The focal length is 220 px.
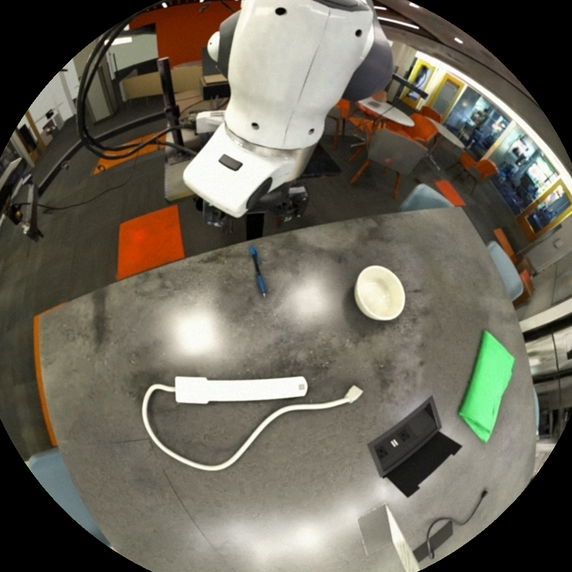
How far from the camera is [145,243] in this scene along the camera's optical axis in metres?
1.528

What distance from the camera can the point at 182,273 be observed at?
46.8cm

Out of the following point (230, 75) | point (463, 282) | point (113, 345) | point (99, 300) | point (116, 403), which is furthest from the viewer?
point (463, 282)

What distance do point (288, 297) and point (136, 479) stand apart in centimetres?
57.7

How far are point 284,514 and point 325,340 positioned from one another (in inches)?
16.93

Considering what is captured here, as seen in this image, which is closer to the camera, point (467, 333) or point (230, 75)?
point (230, 75)

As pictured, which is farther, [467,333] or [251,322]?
[467,333]

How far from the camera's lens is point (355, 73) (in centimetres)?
12.7

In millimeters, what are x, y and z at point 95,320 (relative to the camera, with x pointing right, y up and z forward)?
(-473, -84, 383)

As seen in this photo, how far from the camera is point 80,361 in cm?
33.5

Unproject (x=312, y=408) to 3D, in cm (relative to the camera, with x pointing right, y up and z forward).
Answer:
(5.1, -23.6, 37.0)

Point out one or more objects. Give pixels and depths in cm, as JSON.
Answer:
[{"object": "green folded cloth", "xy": [485, 396], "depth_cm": 41.4}, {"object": "black outlet box lid", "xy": [435, 455], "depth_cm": 32.8}, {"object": "chair", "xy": [394, 145], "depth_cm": 152.7}, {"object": "white bowl", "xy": [375, 282], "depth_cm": 51.7}, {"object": "paper sign", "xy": [369, 517], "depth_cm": 28.1}, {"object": "white power strip", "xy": [283, 387], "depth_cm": 38.1}]

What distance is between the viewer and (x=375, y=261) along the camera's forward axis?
0.565 m

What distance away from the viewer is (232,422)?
36.1cm

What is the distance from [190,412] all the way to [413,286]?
652mm

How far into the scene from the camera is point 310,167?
25.79 inches

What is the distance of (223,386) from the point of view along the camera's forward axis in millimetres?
360

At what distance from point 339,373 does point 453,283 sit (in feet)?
1.740
